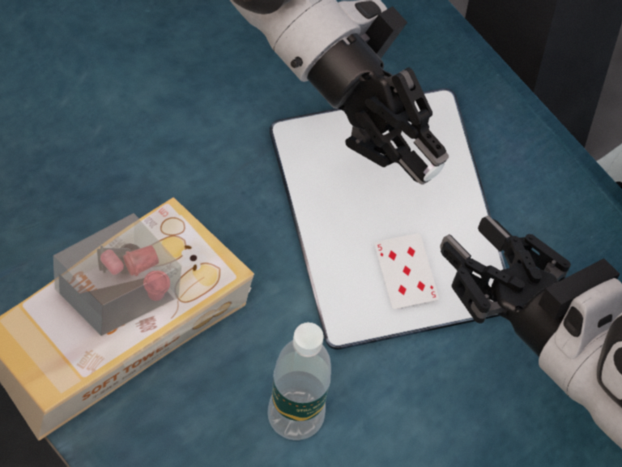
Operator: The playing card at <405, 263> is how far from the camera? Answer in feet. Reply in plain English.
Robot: The camera sees the playing card at <405, 263> at a depth of 12.0 ft.
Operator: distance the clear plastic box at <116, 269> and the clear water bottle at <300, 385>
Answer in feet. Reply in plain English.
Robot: The 3D distance between the clear plastic box at <116, 269> and the clear water bottle at <300, 385> comes to 0.8 ft.
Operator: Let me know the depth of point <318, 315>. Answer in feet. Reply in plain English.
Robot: The estimated depth of point <318, 315> from the camera is 11.9 ft.
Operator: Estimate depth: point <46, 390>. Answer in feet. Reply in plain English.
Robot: Point <46, 390> lies at roughly 11.5 ft from the camera.
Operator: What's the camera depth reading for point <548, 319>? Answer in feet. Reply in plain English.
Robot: Point <548, 319> appears at a camera distance of 11.1 ft.
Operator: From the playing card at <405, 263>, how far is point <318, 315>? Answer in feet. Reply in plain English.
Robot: In the real scene, the playing card at <405, 263> and point <318, 315> are separated by 0.4 ft, point to point.
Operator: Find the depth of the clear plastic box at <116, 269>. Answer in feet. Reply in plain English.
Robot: The camera's distance to the clear plastic box at <116, 269> comes out to 11.4 ft.
